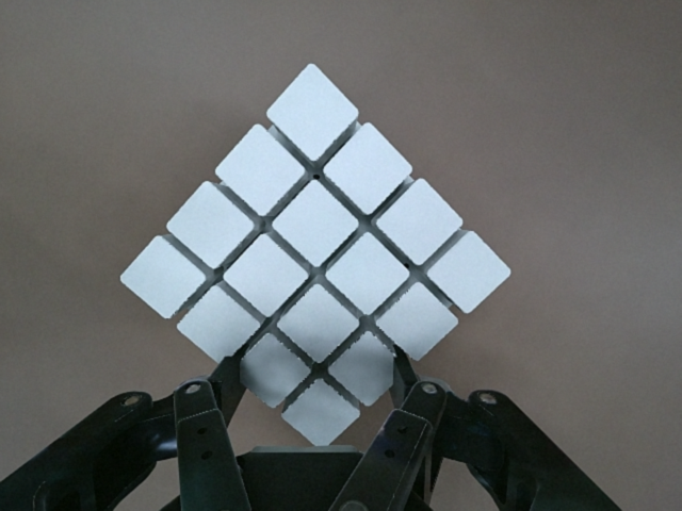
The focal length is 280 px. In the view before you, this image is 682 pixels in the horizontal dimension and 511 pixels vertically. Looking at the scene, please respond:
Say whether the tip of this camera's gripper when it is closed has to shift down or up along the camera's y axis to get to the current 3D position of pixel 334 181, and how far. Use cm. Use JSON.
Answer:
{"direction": "up", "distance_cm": 8.7}

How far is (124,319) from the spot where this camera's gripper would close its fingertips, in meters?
0.153

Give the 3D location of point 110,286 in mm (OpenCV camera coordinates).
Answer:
(-162, 22, 200)

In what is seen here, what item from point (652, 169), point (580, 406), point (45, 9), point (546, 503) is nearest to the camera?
point (546, 503)

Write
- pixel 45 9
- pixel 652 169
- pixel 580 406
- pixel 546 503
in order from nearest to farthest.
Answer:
pixel 546 503 < pixel 45 9 < pixel 652 169 < pixel 580 406

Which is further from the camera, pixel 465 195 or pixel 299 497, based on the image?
pixel 465 195

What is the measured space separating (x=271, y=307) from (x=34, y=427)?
241mm

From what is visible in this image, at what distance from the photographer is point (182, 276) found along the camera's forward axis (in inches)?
4.91

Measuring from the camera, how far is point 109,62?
0.180 metres

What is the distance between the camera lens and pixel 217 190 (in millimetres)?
120

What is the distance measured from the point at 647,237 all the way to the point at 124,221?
0.368 metres

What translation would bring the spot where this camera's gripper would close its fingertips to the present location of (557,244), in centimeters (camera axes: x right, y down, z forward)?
(16.5, -6.3, 4.7)

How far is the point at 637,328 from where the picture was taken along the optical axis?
8.43 inches

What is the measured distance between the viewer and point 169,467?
22.1 cm

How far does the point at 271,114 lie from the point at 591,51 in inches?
8.61

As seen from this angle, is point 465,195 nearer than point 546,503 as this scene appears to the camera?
No

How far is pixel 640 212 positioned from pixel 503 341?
0.132 m

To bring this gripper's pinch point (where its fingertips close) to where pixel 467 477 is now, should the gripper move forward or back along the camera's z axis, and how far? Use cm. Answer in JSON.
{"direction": "forward", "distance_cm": 7.2}

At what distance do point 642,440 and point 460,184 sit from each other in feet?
0.834

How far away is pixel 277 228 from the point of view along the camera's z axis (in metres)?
0.122

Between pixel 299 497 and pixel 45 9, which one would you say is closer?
pixel 299 497

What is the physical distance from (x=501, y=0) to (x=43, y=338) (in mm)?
386

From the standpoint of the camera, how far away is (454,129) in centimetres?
19.1

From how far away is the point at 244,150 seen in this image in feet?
0.385

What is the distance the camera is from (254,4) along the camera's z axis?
178 millimetres

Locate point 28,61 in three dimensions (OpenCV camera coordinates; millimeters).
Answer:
(-197, -122, 179)

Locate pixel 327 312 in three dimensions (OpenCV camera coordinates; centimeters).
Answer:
(-0.6, 2.6, 12.8)
